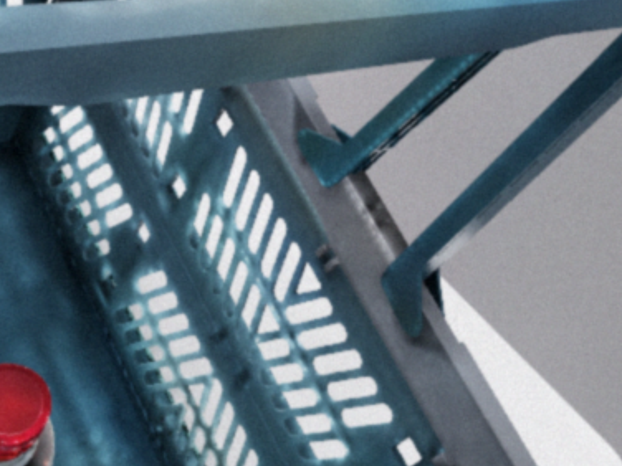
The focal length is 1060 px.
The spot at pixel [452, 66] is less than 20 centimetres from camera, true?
Nope.

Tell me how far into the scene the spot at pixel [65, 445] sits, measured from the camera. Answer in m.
0.564

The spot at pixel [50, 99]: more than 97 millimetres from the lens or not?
Yep.

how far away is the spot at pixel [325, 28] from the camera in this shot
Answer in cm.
20.8

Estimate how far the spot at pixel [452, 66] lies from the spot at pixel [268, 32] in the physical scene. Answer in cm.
18.9

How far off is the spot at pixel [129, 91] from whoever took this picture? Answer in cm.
19.2

